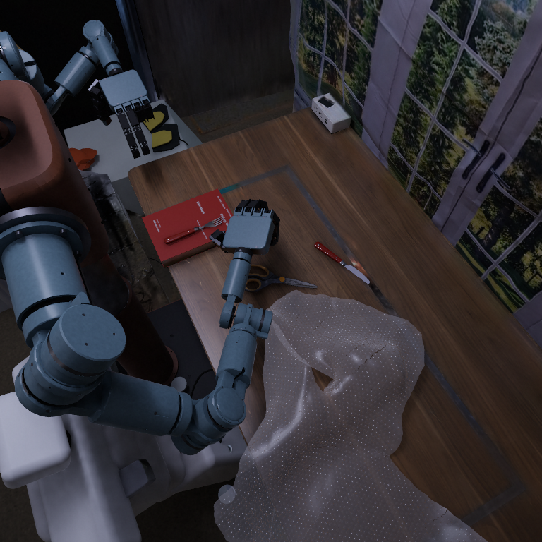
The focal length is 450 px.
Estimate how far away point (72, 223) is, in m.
0.727
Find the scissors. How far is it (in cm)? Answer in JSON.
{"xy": [270, 279], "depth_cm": 121.3}
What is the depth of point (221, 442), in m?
1.515
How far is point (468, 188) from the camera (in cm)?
108.6
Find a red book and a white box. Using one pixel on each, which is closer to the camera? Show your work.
Red book: pixel (210, 211), depth: about 130.0 cm
White box: pixel (329, 118), depth: about 147.3 cm
Comparison: 130.0 < 147.3
Answer: red book
